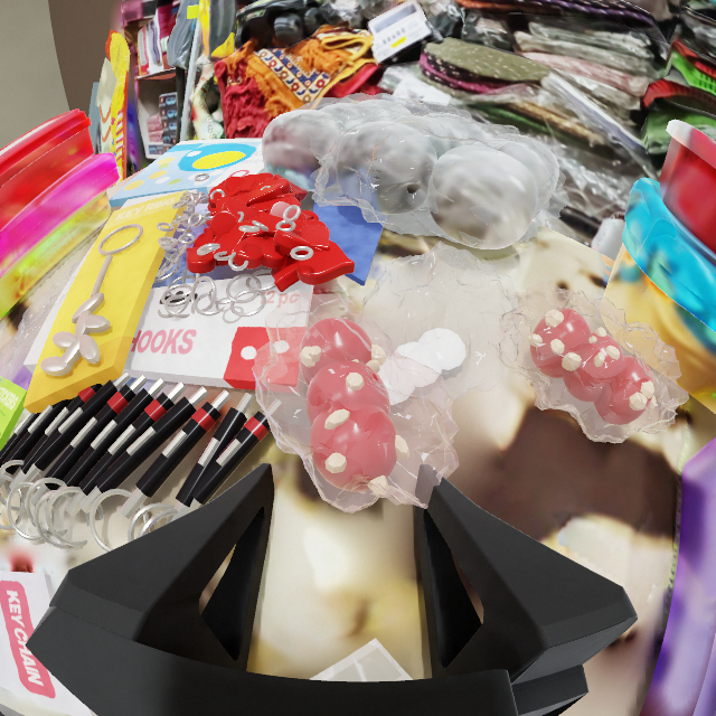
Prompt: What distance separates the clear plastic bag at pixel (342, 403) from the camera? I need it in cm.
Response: 9.3 centimeters

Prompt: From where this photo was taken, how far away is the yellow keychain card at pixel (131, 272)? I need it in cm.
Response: 15.4 centimeters

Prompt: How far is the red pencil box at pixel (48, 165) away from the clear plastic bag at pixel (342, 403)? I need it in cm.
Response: 26.9 centimeters

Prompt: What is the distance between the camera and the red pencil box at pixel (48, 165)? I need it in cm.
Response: 15.2 centimeters

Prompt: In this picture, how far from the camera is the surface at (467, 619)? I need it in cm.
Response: 7.3 centimeters

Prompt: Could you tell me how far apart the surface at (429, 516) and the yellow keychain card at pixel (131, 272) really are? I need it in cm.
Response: 17.8 centimeters

